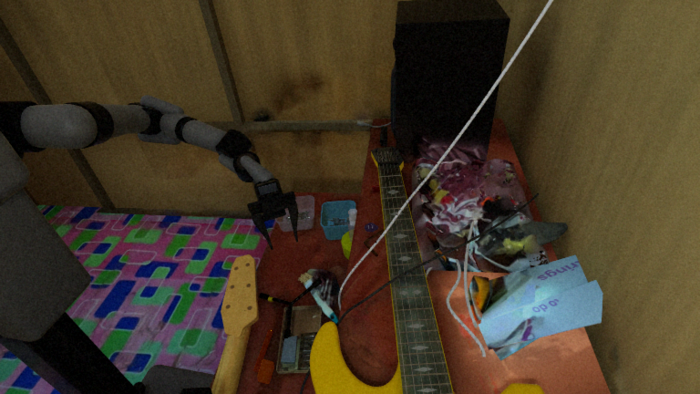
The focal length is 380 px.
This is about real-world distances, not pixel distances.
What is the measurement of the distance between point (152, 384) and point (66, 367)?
0.573 metres

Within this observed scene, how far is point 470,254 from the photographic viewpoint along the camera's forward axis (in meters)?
0.632

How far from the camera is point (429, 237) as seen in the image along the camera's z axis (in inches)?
26.01

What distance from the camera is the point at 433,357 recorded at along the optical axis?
46.1cm

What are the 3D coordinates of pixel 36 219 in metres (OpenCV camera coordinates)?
(-0.603, 0.043, 0.737)

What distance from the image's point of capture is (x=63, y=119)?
2.246ft

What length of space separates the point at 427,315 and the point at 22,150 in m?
0.765

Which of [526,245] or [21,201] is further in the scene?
[21,201]

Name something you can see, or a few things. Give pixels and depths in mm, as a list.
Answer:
- white paint brush (329,314): 882 mm
- shallow rectangular box (299,326): 873 mm

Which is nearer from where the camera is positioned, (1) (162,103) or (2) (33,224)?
(2) (33,224)

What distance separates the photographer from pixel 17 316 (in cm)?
71.7

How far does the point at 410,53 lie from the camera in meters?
0.732

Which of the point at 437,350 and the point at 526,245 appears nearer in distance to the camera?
the point at 437,350

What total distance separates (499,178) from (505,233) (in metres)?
0.169

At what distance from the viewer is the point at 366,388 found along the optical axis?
17.49 inches

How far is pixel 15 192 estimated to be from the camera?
27.49 inches

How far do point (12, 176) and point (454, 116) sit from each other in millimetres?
825

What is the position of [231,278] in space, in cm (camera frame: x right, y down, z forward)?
(-25.6, 17.7, 83.1)
